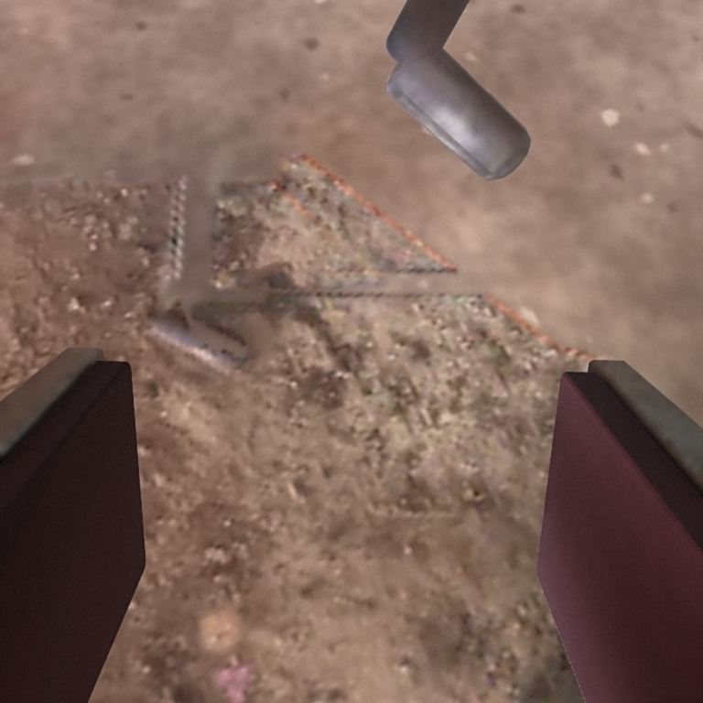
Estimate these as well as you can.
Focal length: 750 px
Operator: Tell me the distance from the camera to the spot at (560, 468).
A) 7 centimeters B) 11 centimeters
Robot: A) 7 centimeters
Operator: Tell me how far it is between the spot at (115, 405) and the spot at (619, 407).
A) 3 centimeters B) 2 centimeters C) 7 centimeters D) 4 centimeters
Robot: D) 4 centimeters
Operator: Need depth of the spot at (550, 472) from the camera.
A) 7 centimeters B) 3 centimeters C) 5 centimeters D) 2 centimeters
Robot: A) 7 centimeters
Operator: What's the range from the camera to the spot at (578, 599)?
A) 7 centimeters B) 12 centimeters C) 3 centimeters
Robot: A) 7 centimeters
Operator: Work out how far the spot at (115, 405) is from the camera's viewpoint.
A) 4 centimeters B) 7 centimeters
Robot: B) 7 centimeters
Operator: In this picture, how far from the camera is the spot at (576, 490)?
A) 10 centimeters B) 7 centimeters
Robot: B) 7 centimeters
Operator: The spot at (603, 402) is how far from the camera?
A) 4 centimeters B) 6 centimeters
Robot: B) 6 centimeters
